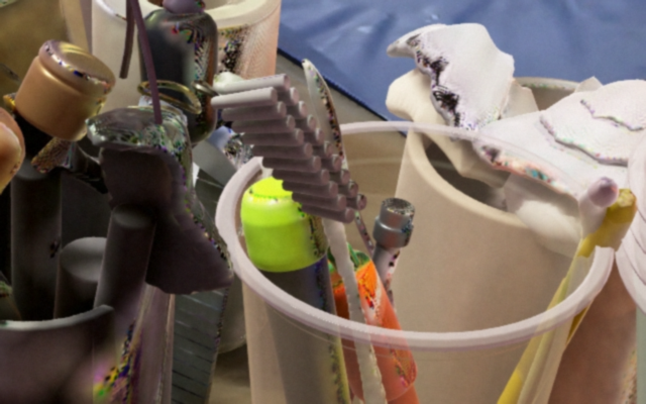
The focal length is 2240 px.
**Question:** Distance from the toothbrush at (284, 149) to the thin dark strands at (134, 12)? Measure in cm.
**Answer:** about 4.5cm

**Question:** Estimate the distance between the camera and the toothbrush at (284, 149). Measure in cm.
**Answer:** about 47.5cm

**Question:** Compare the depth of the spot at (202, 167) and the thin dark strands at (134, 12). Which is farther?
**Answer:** the spot at (202, 167)

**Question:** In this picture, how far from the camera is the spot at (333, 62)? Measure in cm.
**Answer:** about 79.9cm

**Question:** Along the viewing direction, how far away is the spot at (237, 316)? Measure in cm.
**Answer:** about 64.5cm

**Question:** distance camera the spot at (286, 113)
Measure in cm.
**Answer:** about 47.1cm

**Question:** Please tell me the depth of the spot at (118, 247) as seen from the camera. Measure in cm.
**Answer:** about 48.8cm

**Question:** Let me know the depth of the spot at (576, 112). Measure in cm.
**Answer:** about 58.4cm

